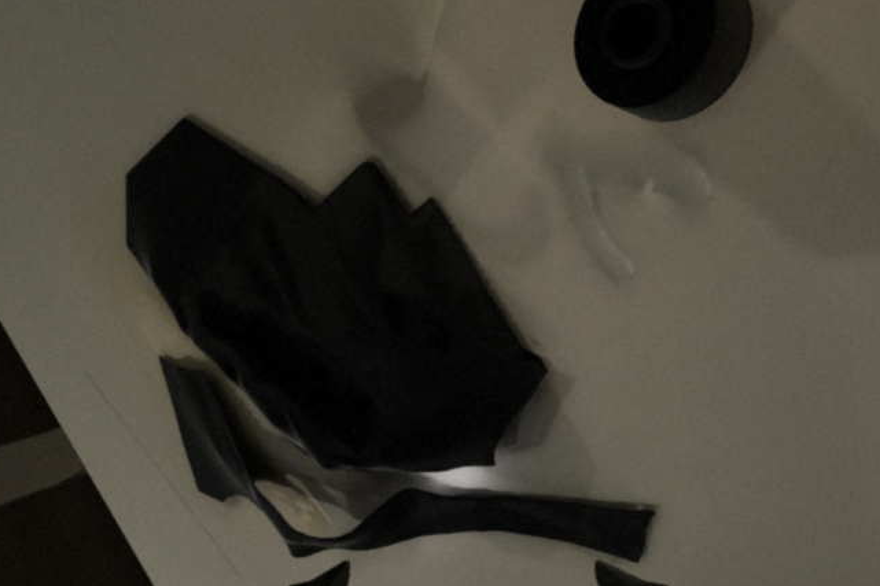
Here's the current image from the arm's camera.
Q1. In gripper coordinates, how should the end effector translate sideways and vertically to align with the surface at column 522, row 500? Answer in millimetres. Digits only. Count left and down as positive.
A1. [-55, 58]

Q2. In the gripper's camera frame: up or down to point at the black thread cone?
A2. up

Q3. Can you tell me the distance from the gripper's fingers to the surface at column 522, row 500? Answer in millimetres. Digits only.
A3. 261

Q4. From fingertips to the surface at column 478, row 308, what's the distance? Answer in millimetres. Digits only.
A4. 223

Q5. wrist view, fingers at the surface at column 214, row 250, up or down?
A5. up

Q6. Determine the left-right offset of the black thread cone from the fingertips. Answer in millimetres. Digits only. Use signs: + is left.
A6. -66

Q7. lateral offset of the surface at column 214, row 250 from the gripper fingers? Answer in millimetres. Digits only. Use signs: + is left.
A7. 207

